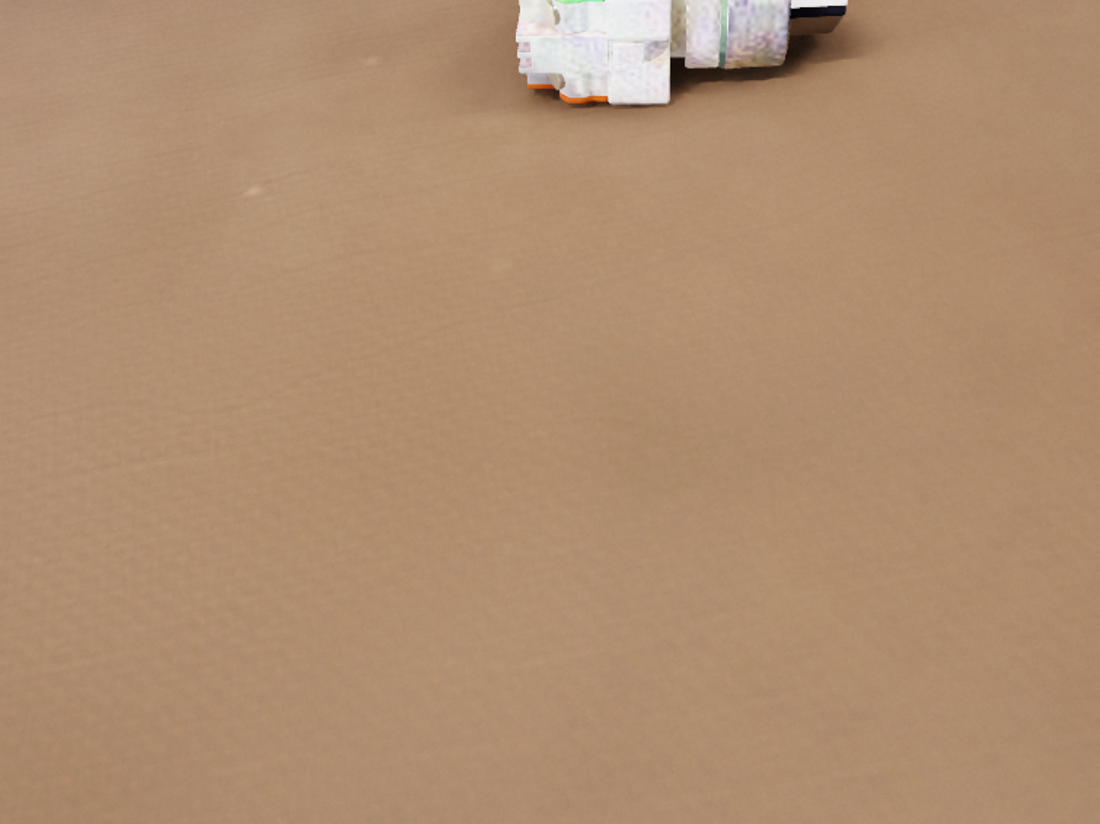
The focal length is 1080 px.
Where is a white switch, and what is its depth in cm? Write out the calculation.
Position in the image: (624, 10)
Endpoints: (520, 10), (846, 10)
Size in pixels = 846 - 520 = 326 px
Real size: about 7.4 cm
Depth = focal length * real size / size in pixels = 1080 * 7.4 / 326 = 24.5 cm
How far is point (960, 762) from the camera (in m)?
0.149
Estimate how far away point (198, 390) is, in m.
0.216
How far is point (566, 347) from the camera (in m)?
0.211
